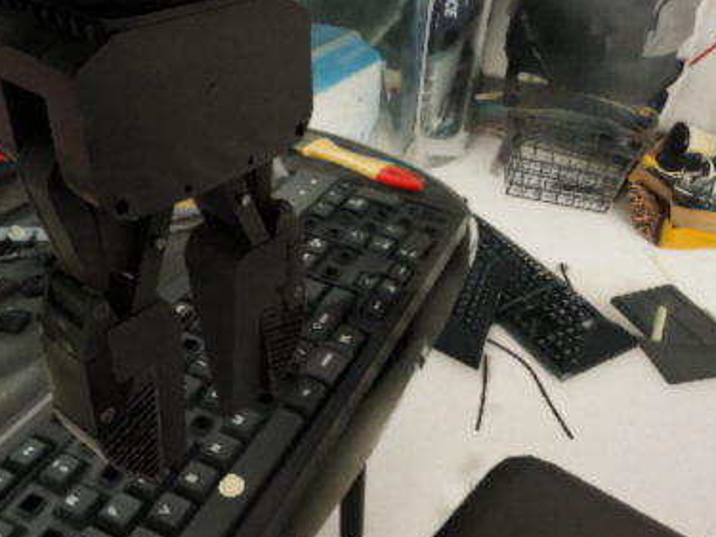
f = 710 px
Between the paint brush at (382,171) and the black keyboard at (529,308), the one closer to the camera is the paint brush.
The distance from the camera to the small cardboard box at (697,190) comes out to 136.1 cm.
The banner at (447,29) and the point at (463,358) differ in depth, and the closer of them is the point at (463,358).
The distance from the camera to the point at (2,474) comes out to 30.9 cm.
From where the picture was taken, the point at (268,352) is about 28.7 cm away.
